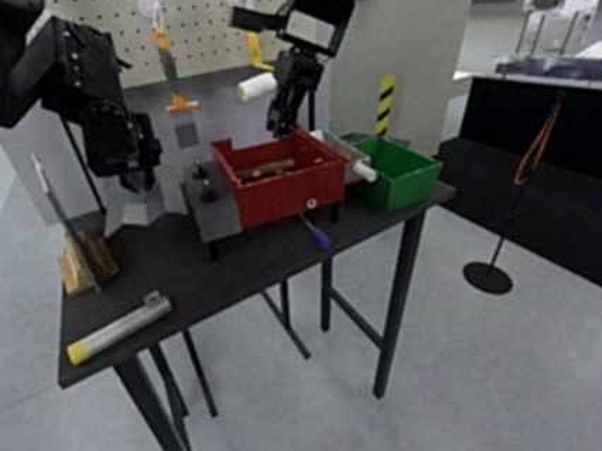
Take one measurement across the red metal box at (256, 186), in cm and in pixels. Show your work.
Real size ≈ 27.2 cm
Edges: (193, 207), (347, 158)
Size in pixels = √((347 - 193)² + (207 - 158)²) = 162 px
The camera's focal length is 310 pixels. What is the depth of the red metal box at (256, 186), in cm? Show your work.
Distance = focal length × real size / size in pixels = 310 × 27.2 / 162 = 52.0 cm
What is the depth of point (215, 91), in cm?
73.5
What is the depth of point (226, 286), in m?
0.484
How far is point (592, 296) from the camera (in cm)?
134.5
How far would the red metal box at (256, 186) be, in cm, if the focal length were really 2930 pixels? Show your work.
Distance = focal length × real size / size in pixels = 2930 × 27.2 / 162 = 492.0 cm
